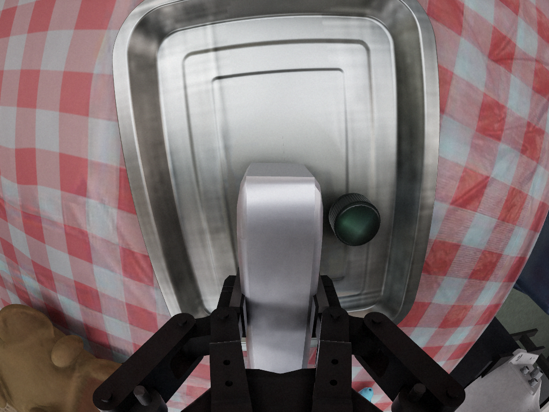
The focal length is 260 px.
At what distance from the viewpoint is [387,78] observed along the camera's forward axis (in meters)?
0.13

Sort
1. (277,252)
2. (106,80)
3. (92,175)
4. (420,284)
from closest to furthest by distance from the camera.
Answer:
1. (277,252)
2. (106,80)
3. (92,175)
4. (420,284)

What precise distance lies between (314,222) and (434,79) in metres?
0.11

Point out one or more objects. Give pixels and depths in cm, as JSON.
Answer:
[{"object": "silver-grey block", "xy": [277, 204], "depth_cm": 10.7}]

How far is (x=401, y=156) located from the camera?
14.8 cm

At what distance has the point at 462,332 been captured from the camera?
0.22m

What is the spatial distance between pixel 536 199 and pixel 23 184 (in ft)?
1.55

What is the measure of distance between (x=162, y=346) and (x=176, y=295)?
0.281 ft

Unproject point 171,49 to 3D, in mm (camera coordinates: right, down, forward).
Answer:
(-60, -92, 128)

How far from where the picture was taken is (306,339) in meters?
0.14

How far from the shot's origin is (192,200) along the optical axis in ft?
0.53

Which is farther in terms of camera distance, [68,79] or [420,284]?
[420,284]

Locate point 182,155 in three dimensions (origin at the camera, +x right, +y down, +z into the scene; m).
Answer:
(-0.056, -0.030, 0.152)

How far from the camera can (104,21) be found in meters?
0.12

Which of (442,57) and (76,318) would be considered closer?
(442,57)

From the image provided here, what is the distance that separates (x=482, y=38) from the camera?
12.1 cm

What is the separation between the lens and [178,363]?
0.329 ft

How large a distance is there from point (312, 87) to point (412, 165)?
7.5cm
